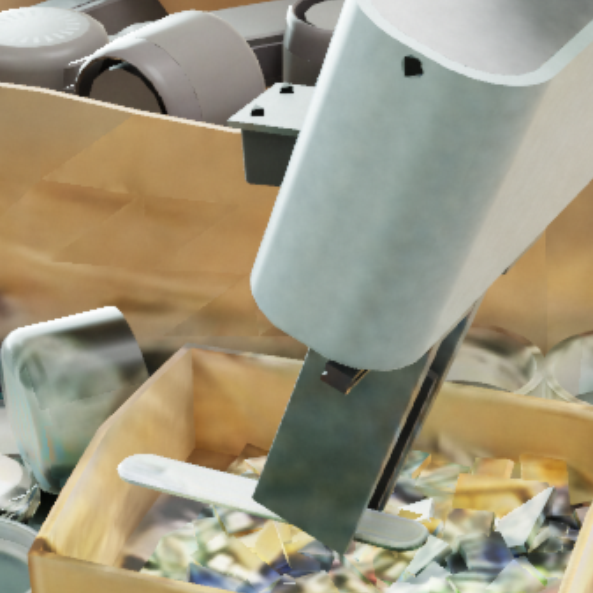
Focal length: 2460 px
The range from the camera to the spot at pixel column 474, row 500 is 801 mm.
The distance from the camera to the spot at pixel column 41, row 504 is 847 mm.
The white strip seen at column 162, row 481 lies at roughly 694 mm from the camera.
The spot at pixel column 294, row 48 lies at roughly 986 mm from the camera.
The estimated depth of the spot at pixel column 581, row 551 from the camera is 725 mm.
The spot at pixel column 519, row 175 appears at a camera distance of 547 mm.
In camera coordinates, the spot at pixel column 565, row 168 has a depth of 599 mm.
